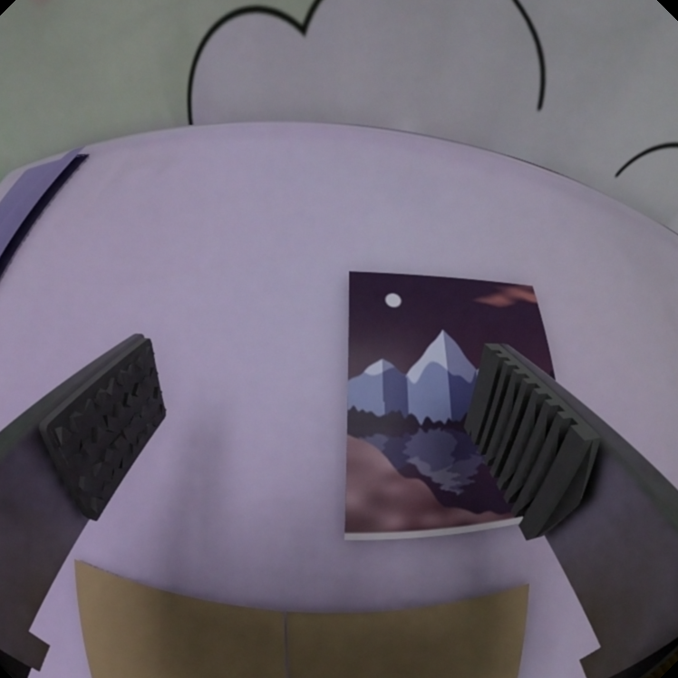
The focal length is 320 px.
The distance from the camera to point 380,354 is 11.9 cm.
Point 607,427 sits 3.8 cm from the camera.
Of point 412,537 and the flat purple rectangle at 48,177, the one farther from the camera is the flat purple rectangle at 48,177.
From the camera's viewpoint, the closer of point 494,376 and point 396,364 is point 494,376.
